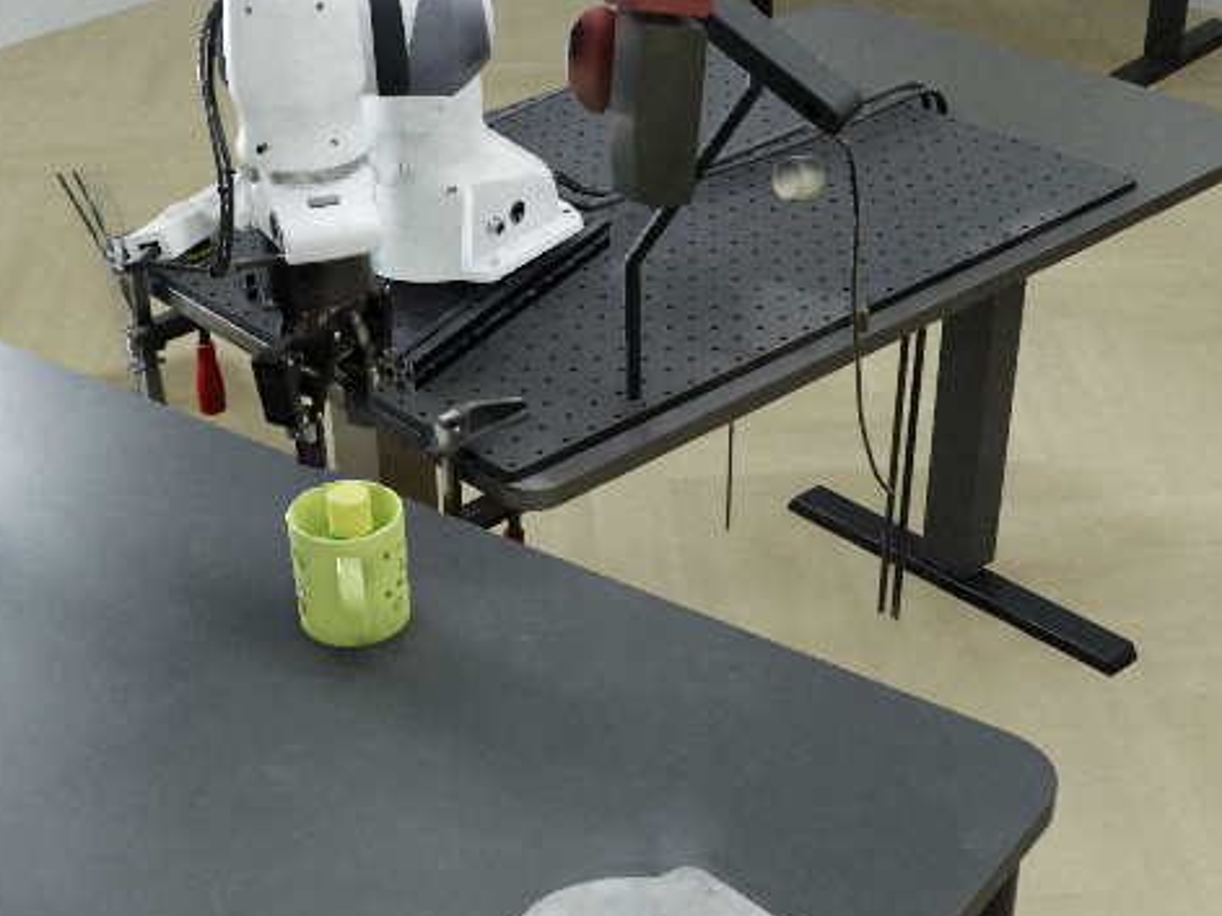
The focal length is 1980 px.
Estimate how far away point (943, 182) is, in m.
2.133
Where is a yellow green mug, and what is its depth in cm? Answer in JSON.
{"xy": [330, 595], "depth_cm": 145.9}
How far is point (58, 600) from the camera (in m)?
1.547
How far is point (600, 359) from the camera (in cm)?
181.0
